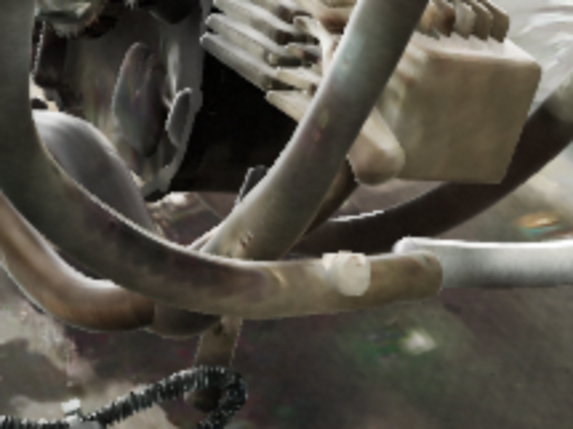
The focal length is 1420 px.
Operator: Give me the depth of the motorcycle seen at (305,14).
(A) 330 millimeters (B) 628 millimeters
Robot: B
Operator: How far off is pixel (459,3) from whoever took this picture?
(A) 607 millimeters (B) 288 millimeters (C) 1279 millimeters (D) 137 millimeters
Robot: A
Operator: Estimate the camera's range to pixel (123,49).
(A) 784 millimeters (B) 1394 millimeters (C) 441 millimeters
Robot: A
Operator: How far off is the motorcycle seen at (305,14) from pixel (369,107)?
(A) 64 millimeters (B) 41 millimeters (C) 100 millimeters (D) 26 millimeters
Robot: C
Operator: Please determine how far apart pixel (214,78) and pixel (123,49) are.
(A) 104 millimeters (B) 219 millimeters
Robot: A
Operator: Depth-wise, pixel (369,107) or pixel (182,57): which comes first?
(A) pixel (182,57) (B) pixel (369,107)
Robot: B
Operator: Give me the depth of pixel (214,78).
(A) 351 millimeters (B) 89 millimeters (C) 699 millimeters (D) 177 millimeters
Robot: C
